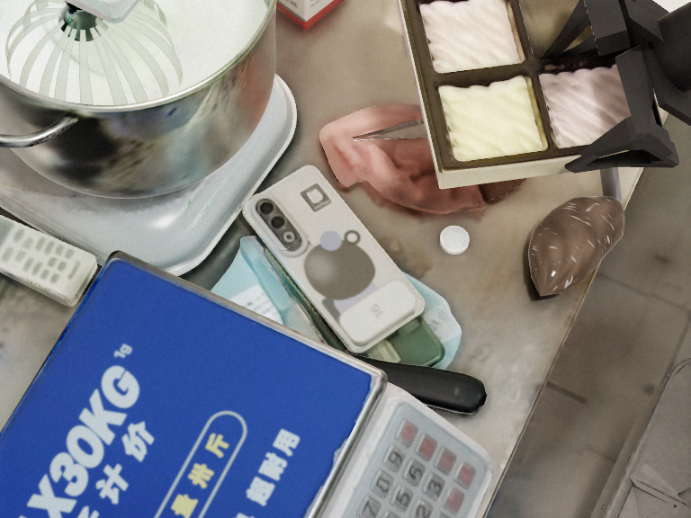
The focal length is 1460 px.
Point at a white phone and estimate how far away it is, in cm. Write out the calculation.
Location: (336, 280)
Edge pixels: (275, 183), (392, 332)
Size in pixels = sqrt((392 - 275)**2 + (332 - 183)**2) = 189 px
Actual size ~ 16.2 cm
Depth = focal length * actual size / size in pixels = 1460 * 16.2 / 189 = 125.1 cm
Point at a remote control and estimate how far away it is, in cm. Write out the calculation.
Location: (24, 247)
Edge pixels: (29, 286), (50, 236)
Size in pixels = sqrt((50 - 29)**2 + (286 - 236)**2) = 54 px
Actual size ~ 4.4 cm
Depth = focal length * actual size / size in pixels = 1460 * 4.4 / 54 = 119.0 cm
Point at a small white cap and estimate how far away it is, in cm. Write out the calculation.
Location: (451, 236)
Edge pixels: (439, 240), (469, 240)
Size in pixels = 469 - 439 = 30 px
Actual size ~ 2.6 cm
Depth = focal length * actual size / size in pixels = 1460 * 2.6 / 30 = 126.5 cm
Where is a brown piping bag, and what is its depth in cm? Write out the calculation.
Location: (569, 254)
Edge pixels: (556, 207), (603, 257)
Size in pixels = sqrt((603 - 556)**2 + (257 - 207)**2) = 69 px
Actual size ~ 5.7 cm
Depth = focal length * actual size / size in pixels = 1460 * 5.7 / 69 = 120.6 cm
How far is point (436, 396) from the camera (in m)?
1.146
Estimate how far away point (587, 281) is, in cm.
121.4
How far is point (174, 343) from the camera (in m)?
1.050
